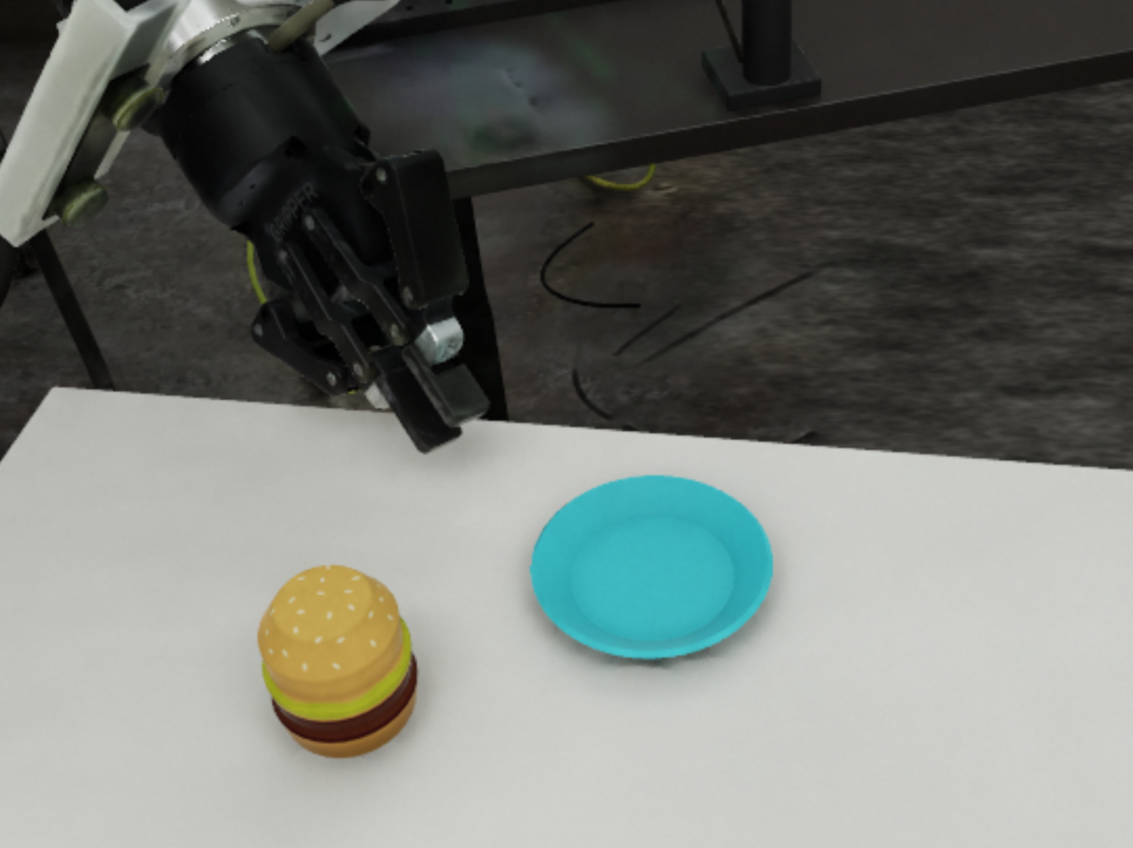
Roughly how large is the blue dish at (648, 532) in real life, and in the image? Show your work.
Physical span ≈ 9.5 cm
Opposite edges: (529, 566), (772, 566)
Span in the image = 772 − 529 = 243 px
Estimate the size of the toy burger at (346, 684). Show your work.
Physical span ≈ 6.9 cm
Opposite edges: (308, 570), (368, 751)
Span in the image = √((368 − 308)² + (751 − 570)²) = 191 px
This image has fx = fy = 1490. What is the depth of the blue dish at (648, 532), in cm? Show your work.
Distance = focal length × physical span / span in the image = 1490 × 9.5 / 243 = 58.3 cm
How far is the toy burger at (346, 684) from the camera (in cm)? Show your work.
Distance = focal length × physical span / span in the image = 1490 × 6.9 / 191 = 53.8 cm
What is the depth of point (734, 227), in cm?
216.5
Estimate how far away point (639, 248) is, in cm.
213.8
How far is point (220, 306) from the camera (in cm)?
208.7
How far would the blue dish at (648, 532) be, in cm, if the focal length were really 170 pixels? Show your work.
Distance = focal length × physical span / span in the image = 170 × 9.5 / 243 = 6.6 cm
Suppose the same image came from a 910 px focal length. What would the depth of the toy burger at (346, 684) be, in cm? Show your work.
Distance = focal length × physical span / span in the image = 910 × 6.9 / 191 = 32.9 cm
